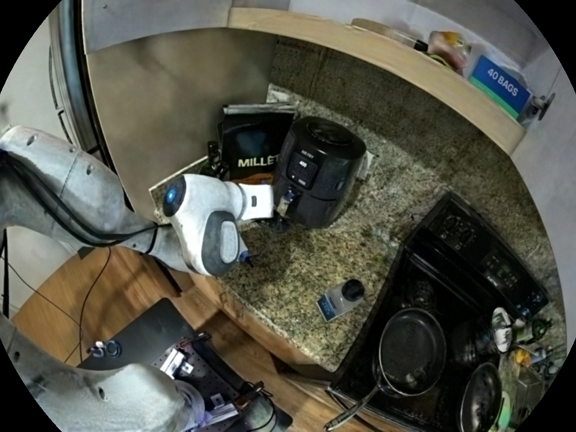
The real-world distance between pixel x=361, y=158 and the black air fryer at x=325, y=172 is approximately 13.0 cm.
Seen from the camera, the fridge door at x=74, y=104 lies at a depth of 27.6 cm.
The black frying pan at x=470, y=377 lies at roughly 39.1 cm from the camera.
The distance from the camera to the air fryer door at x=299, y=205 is 70.4 cm.
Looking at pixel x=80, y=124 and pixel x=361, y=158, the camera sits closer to pixel x=80, y=124.
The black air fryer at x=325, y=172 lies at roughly 59.1 cm from the camera.
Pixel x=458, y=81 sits 24.5 cm from the camera.
